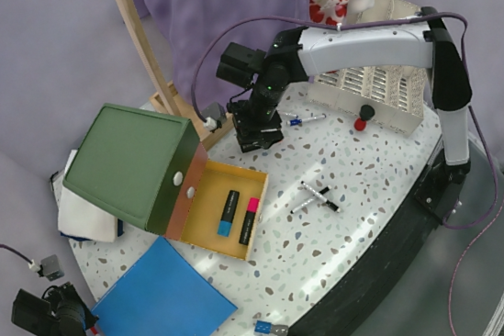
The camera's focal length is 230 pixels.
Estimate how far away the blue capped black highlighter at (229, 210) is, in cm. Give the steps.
Actual size ≈ 7.3 cm
Endpoints: (226, 222), (235, 190)
Size in the image = sqrt((235 - 226)^2 + (222 - 190)^2) = 33 px
Depth = focal length * actual size / size in the image = 230 * 7.3 / 33 = 50.9 cm
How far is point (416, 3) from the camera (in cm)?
52.3
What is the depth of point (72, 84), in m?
0.45
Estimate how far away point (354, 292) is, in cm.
39.8
